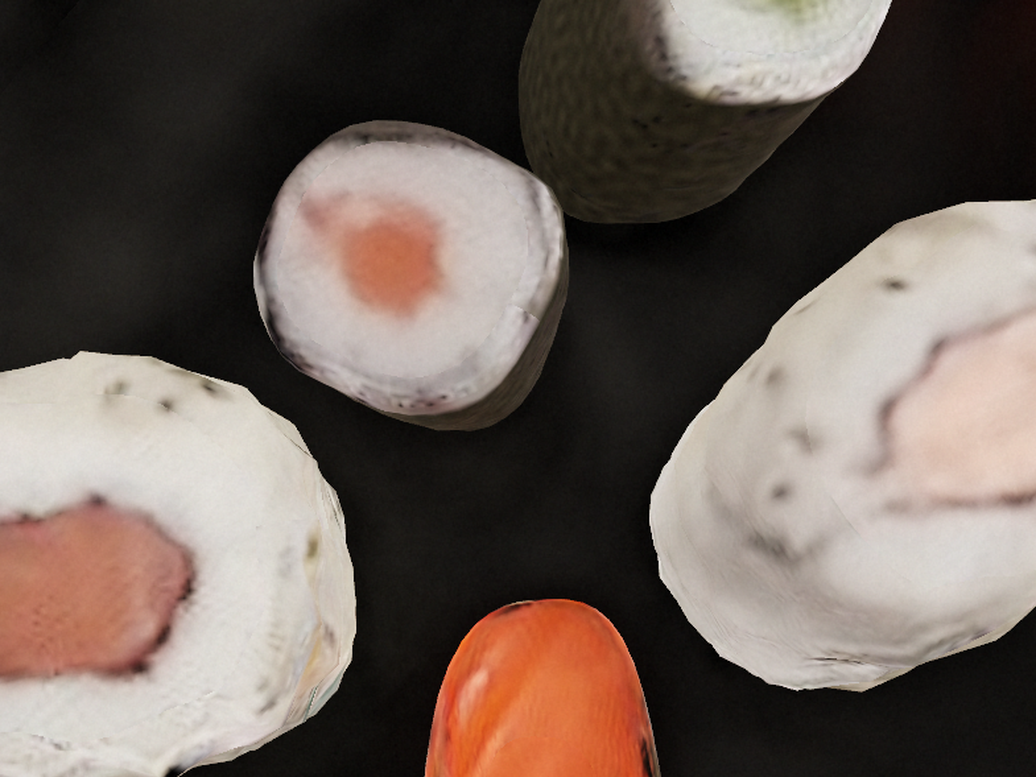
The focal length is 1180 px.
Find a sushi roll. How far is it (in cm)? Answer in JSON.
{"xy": [119, 624], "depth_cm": 11.4}
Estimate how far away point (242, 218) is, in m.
0.157
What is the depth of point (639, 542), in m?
0.151
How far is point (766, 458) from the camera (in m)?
0.115
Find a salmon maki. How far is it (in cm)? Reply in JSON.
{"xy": [454, 276], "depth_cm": 11.9}
